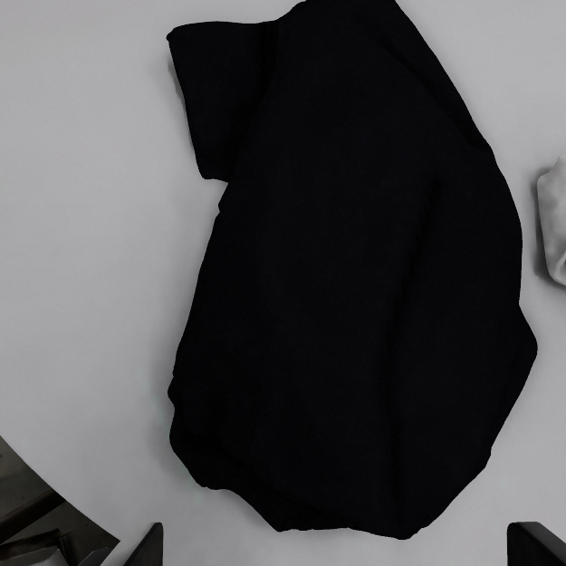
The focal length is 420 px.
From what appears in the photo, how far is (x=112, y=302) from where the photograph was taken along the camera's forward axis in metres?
0.31

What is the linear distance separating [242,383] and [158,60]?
0.25 m

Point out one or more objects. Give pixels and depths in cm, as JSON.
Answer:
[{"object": "black garment", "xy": [369, 288], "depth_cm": 24.8}]

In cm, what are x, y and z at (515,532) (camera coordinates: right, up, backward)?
(5.5, -5.9, -9.5)

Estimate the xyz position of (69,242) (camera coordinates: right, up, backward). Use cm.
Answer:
(-15.9, 3.0, -31.9)

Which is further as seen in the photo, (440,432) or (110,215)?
(110,215)

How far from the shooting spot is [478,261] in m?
0.23

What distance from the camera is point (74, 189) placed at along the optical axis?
12.66 inches

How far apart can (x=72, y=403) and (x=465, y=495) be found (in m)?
0.29

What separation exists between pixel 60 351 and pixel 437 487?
0.27 meters

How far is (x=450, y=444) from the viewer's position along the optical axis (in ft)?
0.75

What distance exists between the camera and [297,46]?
0.778 ft

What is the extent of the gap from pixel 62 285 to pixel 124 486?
15.5cm

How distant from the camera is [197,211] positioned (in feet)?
1.04

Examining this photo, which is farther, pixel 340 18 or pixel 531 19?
pixel 531 19

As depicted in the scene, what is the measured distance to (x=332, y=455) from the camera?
0.792 ft

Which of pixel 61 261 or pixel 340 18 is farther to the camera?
pixel 61 261

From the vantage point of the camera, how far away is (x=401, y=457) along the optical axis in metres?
0.24
